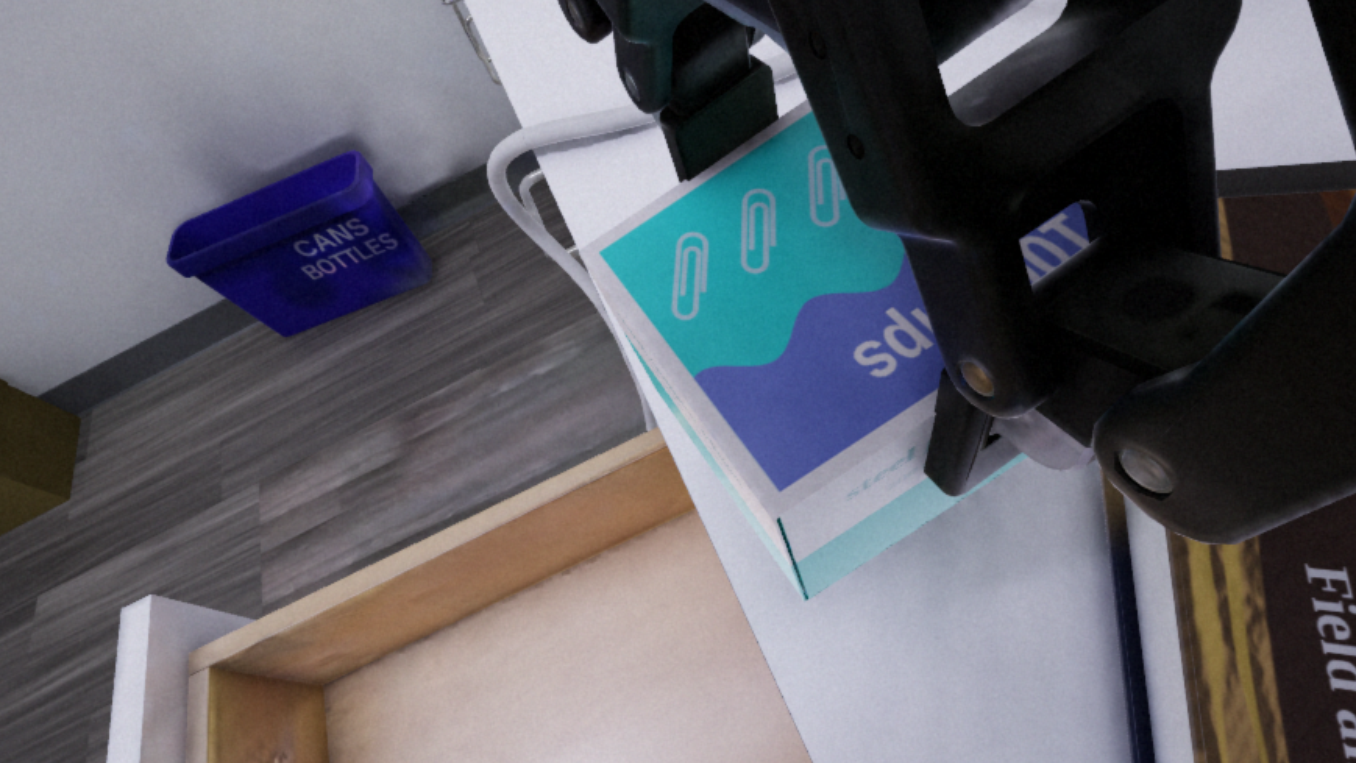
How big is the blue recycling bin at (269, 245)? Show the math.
Real size ≈ 47.9 cm
Edges: (215, 291), (397, 213)
Size in the image = √((397 - 215)² + (291 - 213)²) = 198 px
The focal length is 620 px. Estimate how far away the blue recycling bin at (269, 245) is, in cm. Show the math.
Depth = focal length × real size / size in the image = 620 × 47.9 / 198 = 150.0 cm
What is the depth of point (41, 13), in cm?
112.0
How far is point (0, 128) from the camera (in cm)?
122.8
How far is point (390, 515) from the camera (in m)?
1.333
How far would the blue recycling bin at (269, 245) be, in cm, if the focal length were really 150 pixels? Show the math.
Depth = focal length × real size / size in the image = 150 × 47.9 / 198 = 36.3 cm
